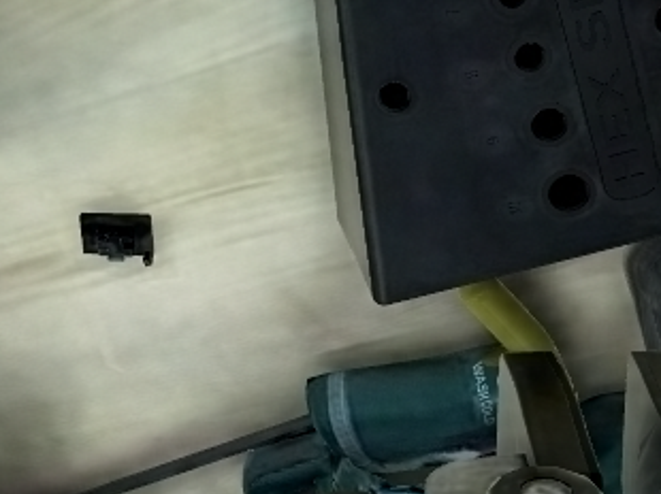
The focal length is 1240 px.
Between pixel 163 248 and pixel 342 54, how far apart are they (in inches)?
4.76

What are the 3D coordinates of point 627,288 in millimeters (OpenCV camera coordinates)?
(105, 15, 438)

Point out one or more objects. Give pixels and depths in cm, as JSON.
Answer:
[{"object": "small black clip", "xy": [137, 235], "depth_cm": 41.8}]

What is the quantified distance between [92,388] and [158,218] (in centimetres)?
8.9

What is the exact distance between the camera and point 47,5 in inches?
14.28

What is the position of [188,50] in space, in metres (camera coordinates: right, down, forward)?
(-0.043, -0.059, 0.373)

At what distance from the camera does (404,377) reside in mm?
446

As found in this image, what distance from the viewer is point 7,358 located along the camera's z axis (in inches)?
18.14

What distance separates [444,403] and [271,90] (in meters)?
0.14

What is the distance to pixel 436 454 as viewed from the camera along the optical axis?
47.0cm

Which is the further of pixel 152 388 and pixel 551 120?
pixel 152 388

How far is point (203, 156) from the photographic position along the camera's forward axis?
39.9 cm

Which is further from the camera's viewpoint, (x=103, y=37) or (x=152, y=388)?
(x=152, y=388)

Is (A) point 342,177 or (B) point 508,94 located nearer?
(B) point 508,94

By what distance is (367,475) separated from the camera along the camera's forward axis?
0.45 meters

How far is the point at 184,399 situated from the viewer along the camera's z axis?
1.561ft

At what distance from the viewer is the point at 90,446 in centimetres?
49.3

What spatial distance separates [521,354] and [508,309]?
0.841 feet
